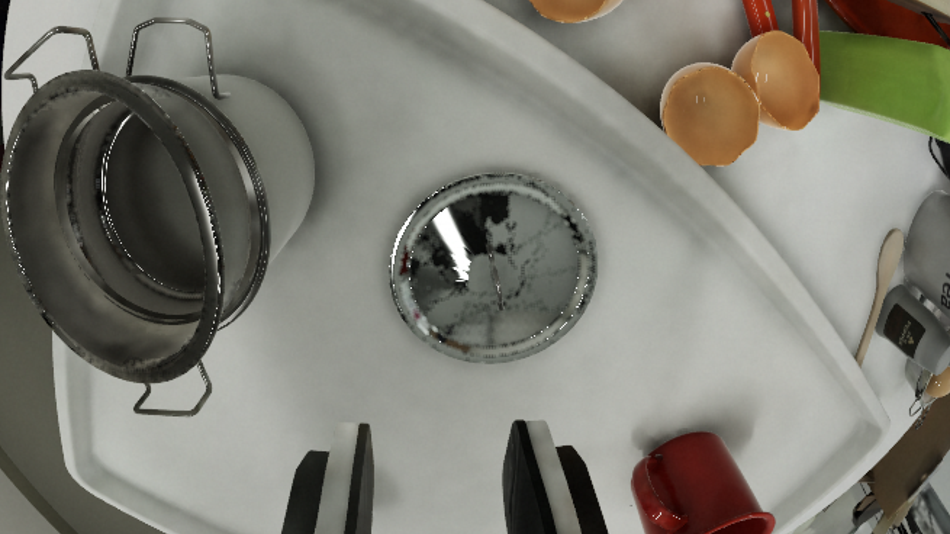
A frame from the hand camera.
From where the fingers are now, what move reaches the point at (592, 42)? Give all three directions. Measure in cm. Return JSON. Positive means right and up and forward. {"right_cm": 7.1, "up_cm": 9.3, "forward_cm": 12.2}
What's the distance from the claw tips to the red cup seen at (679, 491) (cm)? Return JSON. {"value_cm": 22.4}
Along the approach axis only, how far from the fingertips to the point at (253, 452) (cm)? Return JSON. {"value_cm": 12.9}
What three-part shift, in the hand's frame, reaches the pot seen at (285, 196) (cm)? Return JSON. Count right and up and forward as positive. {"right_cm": -5.0, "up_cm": 3.3, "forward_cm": 8.0}
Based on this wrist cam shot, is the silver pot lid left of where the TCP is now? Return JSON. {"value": false}
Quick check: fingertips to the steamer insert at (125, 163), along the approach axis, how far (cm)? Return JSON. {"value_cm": 8.0}
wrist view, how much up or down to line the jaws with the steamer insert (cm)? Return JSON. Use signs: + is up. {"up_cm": 5.2}
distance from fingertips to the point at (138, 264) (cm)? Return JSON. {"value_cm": 14.2}
